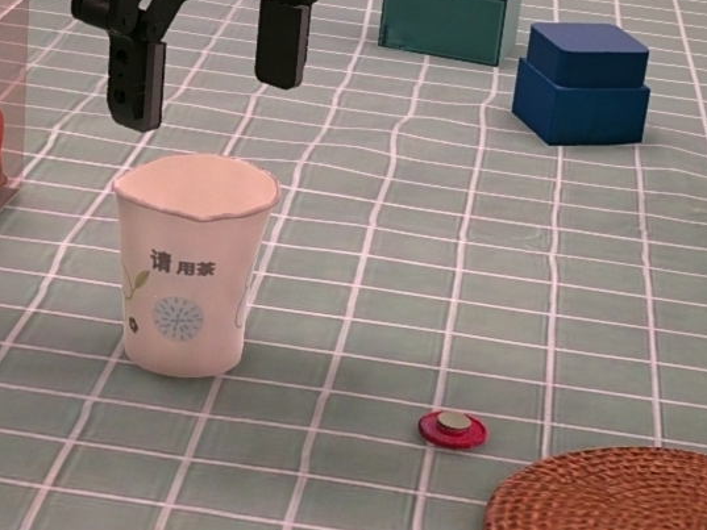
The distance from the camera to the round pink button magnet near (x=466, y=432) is 80.5 cm.
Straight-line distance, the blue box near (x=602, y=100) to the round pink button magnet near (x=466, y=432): 41.2 cm.
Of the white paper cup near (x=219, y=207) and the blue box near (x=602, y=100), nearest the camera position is the white paper cup.
